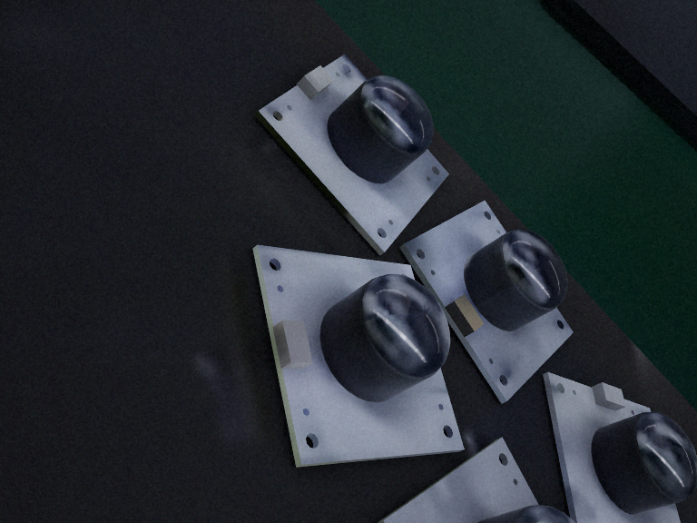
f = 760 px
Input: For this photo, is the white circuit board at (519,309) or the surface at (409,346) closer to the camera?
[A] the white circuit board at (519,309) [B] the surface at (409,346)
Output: [B]
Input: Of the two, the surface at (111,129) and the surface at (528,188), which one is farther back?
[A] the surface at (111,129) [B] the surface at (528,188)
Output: [B]
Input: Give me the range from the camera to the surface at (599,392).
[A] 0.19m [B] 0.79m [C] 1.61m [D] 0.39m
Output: [A]
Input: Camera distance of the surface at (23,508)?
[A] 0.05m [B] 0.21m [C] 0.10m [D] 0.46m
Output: [C]
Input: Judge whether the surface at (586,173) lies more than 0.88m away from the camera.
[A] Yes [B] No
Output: [B]
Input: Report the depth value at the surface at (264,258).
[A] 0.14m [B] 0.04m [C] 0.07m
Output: [A]
